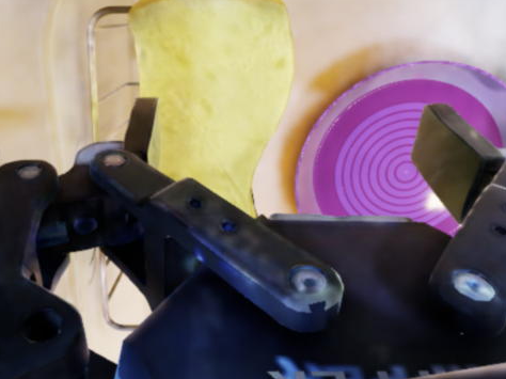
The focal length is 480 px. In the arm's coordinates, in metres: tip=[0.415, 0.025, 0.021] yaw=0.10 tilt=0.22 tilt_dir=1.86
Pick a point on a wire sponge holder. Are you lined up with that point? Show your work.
Wire sponge holder: at (116, 11)
Where the gripper would land: (268, 90)
Offset right in the picture: about -0.068 m
Offset up in the picture: about 0.031 m
Picture right, in the arm's axes = (cos(yaw), sin(yaw)) = (cos(0.10), sin(0.10)) = (0.995, 0.100)
Picture up, in the arm's axes = (-sin(yaw), cos(yaw)) = (-0.100, 0.995)
Move = offset right * picture right + offset up * picture up = -0.068 * (0.995, 0.100) + 0.031 * (-0.100, 0.995) = (-0.071, 0.024) m
New position = tip + move = (0.415, 0.025) + (-0.071, 0.024) = (0.344, 0.049) m
Distance to move = sqrt((-0.071)^2 + 0.024^2) = 0.075 m
Lined up (within 0.02 m)? 0.075 >= 0.02, so no
